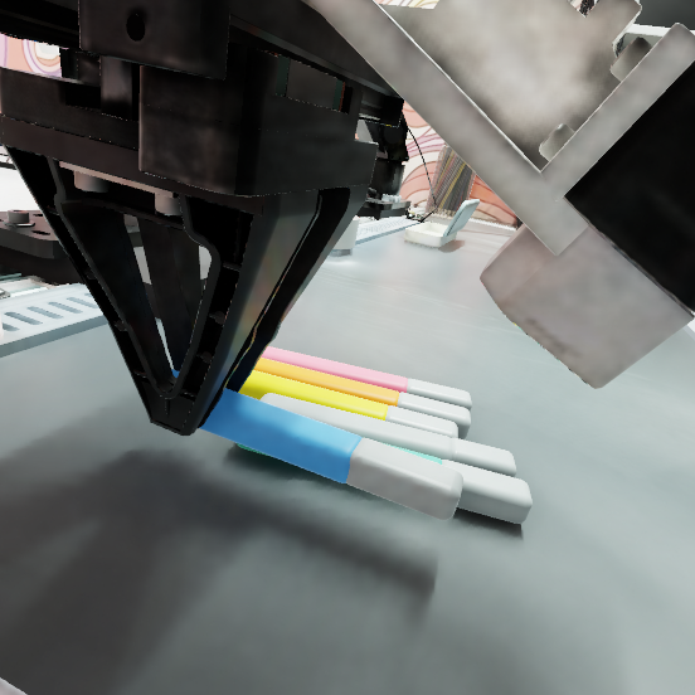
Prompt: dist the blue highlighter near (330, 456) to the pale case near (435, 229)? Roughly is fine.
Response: Going straight from the blue highlighter near (330, 456) to the pale case near (435, 229) covers 69 centimeters.

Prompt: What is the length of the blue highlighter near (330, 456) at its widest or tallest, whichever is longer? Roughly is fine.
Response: The true length of the blue highlighter near (330, 456), not its pixel size, is 4 centimeters.

